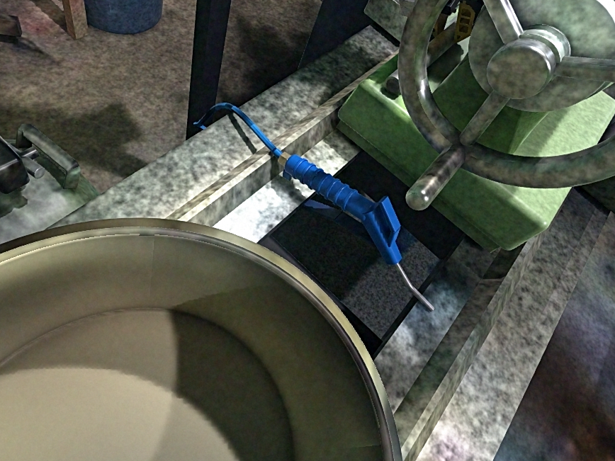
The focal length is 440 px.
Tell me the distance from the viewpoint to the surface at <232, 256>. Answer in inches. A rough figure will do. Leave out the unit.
11
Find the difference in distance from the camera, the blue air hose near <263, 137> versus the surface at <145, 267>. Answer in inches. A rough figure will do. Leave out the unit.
7
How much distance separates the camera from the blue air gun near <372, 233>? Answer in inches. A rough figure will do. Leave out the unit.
18
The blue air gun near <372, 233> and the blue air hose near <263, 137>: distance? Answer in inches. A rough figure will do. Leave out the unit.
6
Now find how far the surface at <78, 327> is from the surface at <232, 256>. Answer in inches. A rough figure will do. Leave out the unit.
6
